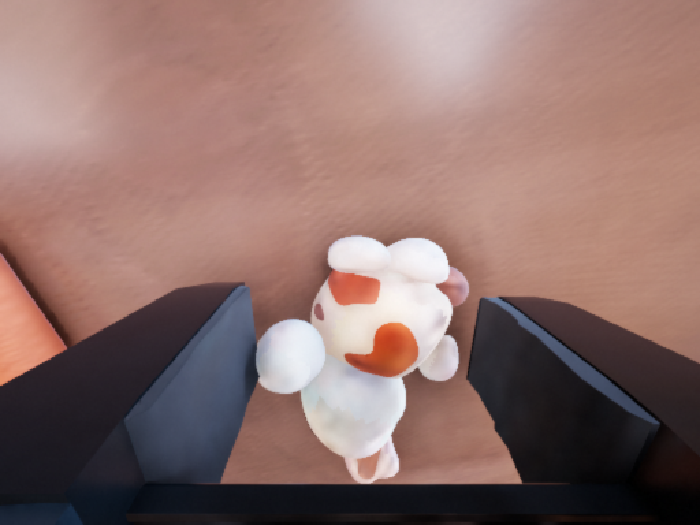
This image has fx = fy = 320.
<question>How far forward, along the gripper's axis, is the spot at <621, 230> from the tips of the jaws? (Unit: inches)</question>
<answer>Roughly 1.0 in.</answer>
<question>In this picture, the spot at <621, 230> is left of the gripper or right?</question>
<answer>Easy: right.</answer>
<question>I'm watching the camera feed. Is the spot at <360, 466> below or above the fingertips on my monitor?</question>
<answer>In the picture, the spot at <360, 466> is below the fingertips.</answer>
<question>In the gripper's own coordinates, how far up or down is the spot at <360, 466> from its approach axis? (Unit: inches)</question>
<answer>It's 2.5 in down.</answer>
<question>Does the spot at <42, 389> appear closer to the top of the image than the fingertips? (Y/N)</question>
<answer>N.</answer>
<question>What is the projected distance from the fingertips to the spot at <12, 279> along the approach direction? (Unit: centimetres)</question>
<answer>Roughly 2.0 cm ahead of the tips.</answer>
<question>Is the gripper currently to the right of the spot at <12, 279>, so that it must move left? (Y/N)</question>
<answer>Y.</answer>
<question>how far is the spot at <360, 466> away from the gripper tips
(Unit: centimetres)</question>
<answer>The gap is 6.4 cm.</answer>
